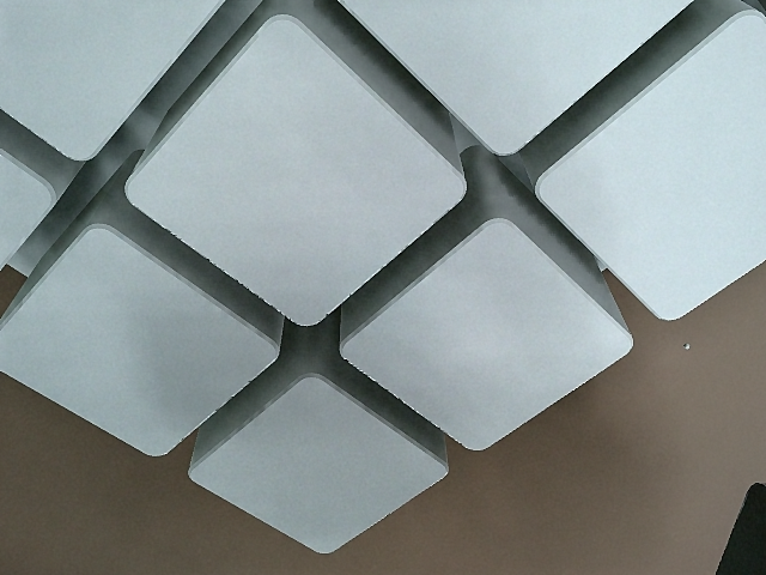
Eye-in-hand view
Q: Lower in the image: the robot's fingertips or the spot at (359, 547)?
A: The spot at (359, 547).
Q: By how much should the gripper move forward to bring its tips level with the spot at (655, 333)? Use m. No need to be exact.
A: About 0.04 metres.
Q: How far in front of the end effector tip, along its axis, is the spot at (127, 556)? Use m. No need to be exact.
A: About 0.03 metres.
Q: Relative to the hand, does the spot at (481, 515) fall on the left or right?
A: Right.
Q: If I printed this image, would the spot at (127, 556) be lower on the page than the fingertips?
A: Yes.
